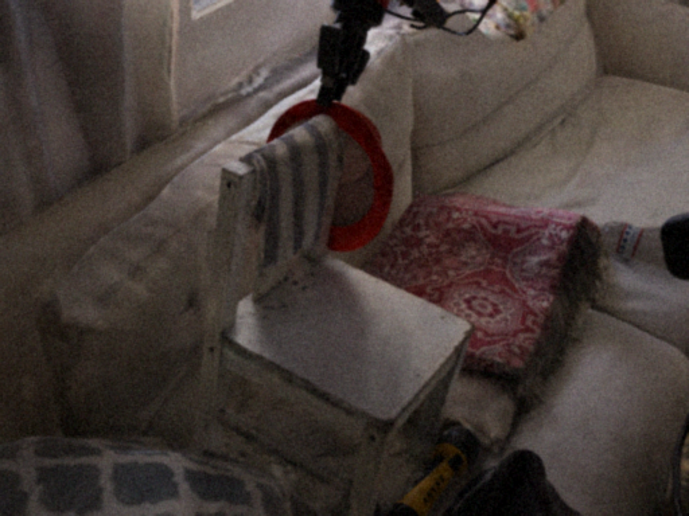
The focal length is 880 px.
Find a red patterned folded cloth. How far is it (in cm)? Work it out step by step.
Pixel: (506, 255)
Opposite edges: (399, 218), (581, 326)
Span in the image = √((581 − 399)² + (326 − 218)²) = 212 px
Real span ≈ 38.9 cm
Distance from the camera = focal length × real span / span in the image = 880 × 38.9 / 212 = 161.5 cm
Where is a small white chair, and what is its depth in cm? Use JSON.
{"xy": [382, 352], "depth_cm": 119.9}
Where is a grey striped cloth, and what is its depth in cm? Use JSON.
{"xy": [300, 164], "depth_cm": 114.6}
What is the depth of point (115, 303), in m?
1.17
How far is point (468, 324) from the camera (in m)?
1.28
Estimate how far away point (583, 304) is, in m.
1.57
